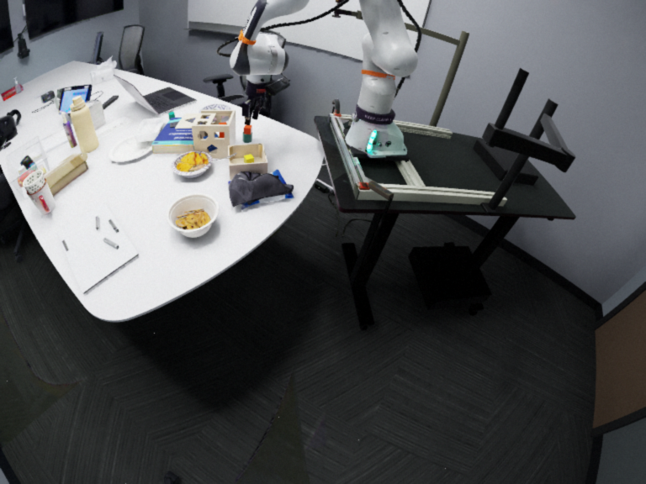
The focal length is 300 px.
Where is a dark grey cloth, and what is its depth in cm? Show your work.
Position in the image: (267, 182)
Edge pixels: (228, 190), (282, 182)
Apparent span = √((282 − 228)² + (190 − 182)²) = 55 px
Physical span ≈ 16.9 cm
Distance from the camera = focal length × physical span / apparent span = 300 × 16.9 / 55 = 92.2 cm
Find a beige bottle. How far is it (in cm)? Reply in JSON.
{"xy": [87, 134], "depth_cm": 91.9}
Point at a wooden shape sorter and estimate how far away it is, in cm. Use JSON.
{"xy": [230, 135], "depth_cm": 97.9}
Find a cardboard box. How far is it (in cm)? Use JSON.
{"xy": [64, 175], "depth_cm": 78.4}
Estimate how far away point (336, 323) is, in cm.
151.6
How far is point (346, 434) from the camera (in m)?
1.137
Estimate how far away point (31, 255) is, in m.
1.389
